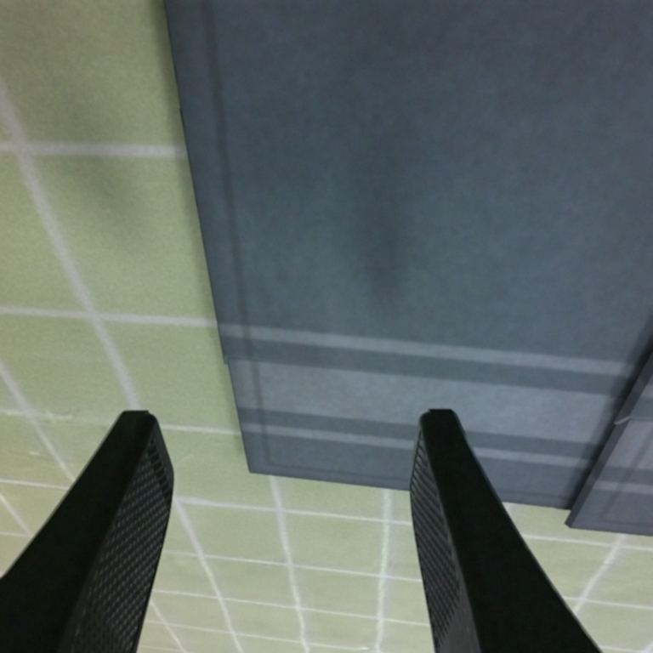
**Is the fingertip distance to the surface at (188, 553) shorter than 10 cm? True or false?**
false

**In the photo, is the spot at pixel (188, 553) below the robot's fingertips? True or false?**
true

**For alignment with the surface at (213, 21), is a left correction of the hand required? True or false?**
true

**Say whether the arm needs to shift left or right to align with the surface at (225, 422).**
left

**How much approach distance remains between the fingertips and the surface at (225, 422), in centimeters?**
4.4 cm

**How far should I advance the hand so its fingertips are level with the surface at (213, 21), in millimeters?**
34 mm

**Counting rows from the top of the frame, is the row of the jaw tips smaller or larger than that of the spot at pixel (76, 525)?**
smaller

